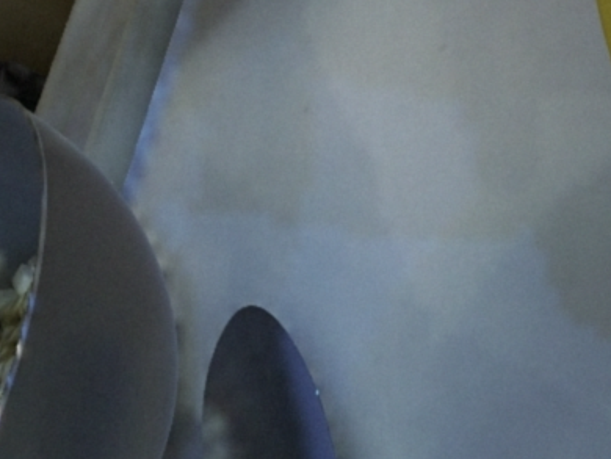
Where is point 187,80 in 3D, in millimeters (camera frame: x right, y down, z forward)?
(-34, -43, 276)

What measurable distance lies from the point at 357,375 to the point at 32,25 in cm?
141.2

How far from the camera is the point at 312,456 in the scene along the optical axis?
0.582 feet

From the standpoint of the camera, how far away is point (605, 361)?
0.505 ft

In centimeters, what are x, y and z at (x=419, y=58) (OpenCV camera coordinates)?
(2.4, -3.7, 20.9)

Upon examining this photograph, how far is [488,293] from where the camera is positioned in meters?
0.174

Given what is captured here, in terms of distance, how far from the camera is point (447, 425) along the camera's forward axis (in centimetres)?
17.1

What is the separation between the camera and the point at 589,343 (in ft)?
0.514

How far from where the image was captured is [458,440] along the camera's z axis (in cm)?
16.8

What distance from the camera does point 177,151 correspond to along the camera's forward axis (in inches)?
10.48

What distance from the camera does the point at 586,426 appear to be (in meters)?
0.152

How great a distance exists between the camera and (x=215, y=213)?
0.796 ft

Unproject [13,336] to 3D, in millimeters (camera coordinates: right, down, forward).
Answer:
(-74, 27, 241)
